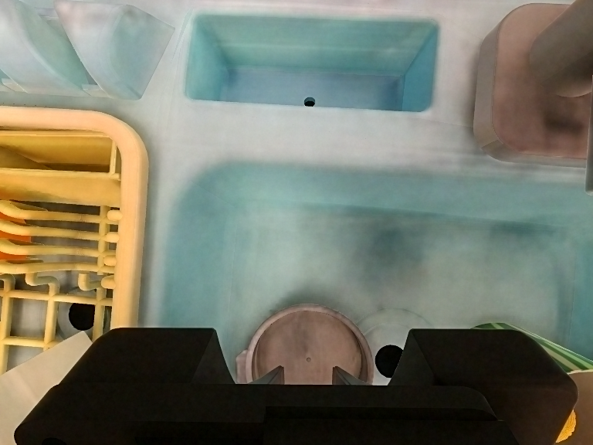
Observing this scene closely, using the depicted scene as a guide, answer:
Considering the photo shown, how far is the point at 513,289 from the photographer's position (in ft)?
0.532

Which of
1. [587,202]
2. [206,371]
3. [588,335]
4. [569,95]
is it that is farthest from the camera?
[588,335]

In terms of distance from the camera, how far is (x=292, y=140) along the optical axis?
11.4 cm

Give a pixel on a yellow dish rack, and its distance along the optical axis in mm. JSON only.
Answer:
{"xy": [80, 161], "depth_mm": 148}

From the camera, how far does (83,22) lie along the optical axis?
0.318 ft

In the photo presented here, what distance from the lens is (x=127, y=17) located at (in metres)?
0.100

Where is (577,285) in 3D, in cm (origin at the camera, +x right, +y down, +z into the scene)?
(14.8, 3.3, 15.8)

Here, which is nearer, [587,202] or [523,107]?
[523,107]

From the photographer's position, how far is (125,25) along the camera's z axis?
0.101 m

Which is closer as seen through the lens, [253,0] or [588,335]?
[253,0]

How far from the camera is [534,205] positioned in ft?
0.445

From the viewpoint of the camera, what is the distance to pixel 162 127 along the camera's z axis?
11.6cm

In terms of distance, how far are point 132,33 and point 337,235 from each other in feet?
0.408

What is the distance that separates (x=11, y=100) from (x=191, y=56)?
2.90 inches

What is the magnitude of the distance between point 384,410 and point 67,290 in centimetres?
19.8

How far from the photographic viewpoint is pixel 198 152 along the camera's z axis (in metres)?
0.116

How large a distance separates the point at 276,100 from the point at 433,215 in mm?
101

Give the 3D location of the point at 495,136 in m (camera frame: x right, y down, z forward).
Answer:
(0.067, -0.029, 0.101)
